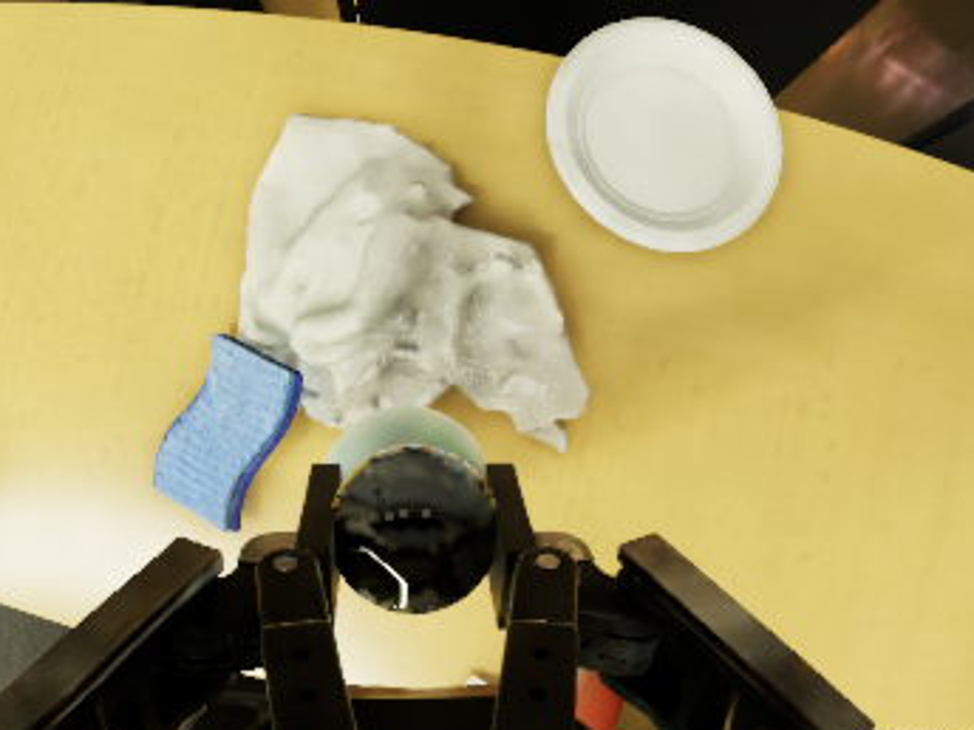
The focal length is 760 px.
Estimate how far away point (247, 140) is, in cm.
50.0
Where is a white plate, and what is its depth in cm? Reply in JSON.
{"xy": [649, 174], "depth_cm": 48.8}
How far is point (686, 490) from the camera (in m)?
0.471
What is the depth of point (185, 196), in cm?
49.8
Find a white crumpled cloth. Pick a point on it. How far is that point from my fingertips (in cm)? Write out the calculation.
Where the fingertips would meet: pixel (413, 496), depth ≈ 18.5 cm
White crumpled cloth: pixel (352, 188), depth ≈ 46.7 cm
Forward = object depth - fingertip depth = 46.7 - 18.5 = 28.2 cm
Right of the fingertips ≈ -3.3 cm
Down from the fingertips ≈ -13.3 cm
Total distance = sqrt(forward^2 + right^2 + down^2) = sqrt(28.2^2 + (-3.3)^2 + (-13.3)^2) = 31.4 cm
